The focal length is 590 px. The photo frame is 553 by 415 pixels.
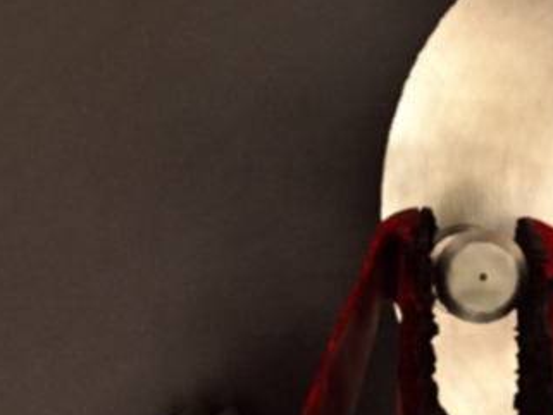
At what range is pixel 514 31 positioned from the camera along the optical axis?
10.7cm

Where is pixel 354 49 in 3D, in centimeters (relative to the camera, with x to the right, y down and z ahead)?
(1.9, -4.0, 14.3)

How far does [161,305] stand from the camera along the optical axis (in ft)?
0.485

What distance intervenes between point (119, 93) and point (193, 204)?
0.125 feet

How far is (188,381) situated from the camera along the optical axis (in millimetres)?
144

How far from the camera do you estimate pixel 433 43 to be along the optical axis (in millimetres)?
111

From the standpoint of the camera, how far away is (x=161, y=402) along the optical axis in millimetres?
146

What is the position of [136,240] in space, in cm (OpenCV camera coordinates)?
(-3.7, 0.9, 15.1)

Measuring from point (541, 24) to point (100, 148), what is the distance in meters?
0.115

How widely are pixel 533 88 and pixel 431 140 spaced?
2.3 centimetres

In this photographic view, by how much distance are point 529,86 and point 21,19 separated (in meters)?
0.149

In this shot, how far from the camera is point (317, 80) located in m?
0.144

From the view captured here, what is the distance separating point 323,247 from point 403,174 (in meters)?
0.036

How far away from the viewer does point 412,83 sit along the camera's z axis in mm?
111

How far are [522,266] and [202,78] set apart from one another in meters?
0.099

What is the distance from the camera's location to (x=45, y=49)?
16.4 cm

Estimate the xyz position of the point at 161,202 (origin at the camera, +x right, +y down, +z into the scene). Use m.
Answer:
(-0.030, -0.001, 0.150)

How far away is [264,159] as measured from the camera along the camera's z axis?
145 millimetres
